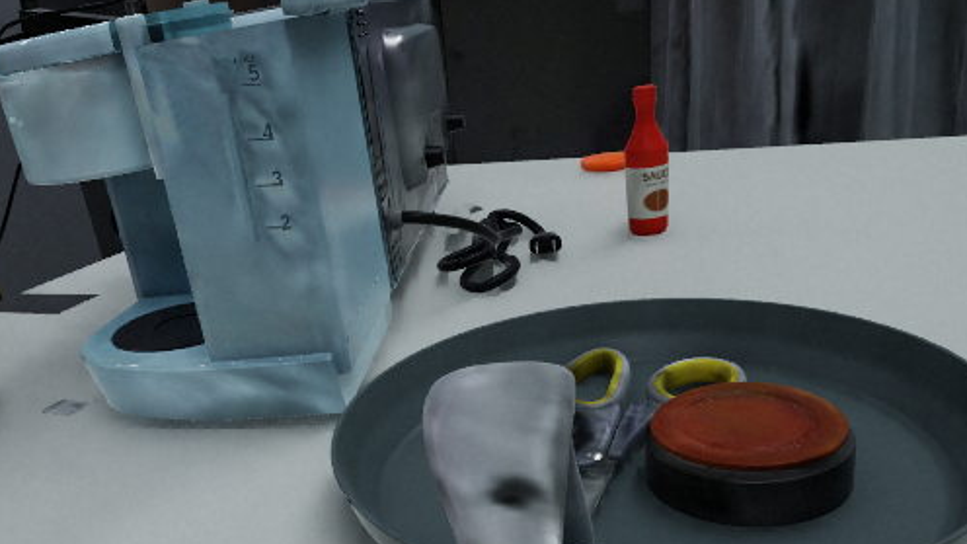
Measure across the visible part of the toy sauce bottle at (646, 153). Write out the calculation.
Real size ≈ 11.0 cm
Endpoints: (646, 86), (646, 235)
Size in pixels = 235 - 86 = 149 px
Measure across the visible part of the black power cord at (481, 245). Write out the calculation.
Real size ≈ 5.0 cm
Endpoints: (481, 220), (482, 292)
Size in pixels = √((482 - 481)² + (292 - 220)²) = 72 px
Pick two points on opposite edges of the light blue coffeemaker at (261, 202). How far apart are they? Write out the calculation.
Real size ≈ 21.3 cm
Endpoints: (197, 0), (329, 413)
Size in pixels = √((329 - 197)² + (413 - 0)²) = 434 px
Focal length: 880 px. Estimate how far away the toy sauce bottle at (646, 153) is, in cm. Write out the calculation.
Distance from the camera = focal length · real size / size in pixels = 880 · 11.0 / 149 = 65.0 cm
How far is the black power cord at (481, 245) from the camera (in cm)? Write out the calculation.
Distance from the camera = focal length · real size / size in pixels = 880 · 5.0 / 72 = 61.1 cm
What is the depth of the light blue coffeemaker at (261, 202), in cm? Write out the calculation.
Distance from the camera = focal length · real size / size in pixels = 880 · 21.3 / 434 = 43.2 cm
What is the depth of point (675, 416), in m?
0.350
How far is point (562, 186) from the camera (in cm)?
88.9
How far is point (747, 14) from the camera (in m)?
1.839
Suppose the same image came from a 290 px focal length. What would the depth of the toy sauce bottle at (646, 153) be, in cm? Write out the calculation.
Distance from the camera = focal length · real size / size in pixels = 290 · 11.0 / 149 = 21.4 cm
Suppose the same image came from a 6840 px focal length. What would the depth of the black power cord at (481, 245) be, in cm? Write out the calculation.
Distance from the camera = focal length · real size / size in pixels = 6840 · 5.0 / 72 = 475.0 cm
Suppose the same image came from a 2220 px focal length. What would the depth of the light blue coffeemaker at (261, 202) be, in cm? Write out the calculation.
Distance from the camera = focal length · real size / size in pixels = 2220 · 21.3 / 434 = 109.0 cm
